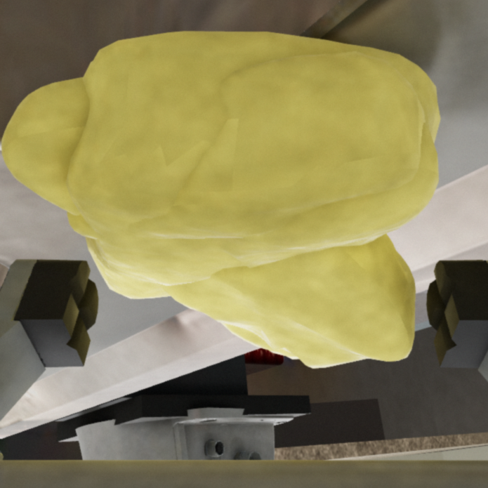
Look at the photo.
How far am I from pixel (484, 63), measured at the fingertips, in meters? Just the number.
0.065
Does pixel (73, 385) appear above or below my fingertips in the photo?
below
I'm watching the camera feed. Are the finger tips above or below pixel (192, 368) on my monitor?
above
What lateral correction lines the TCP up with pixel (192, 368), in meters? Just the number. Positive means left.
+0.040
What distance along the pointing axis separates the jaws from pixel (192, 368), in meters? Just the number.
0.076
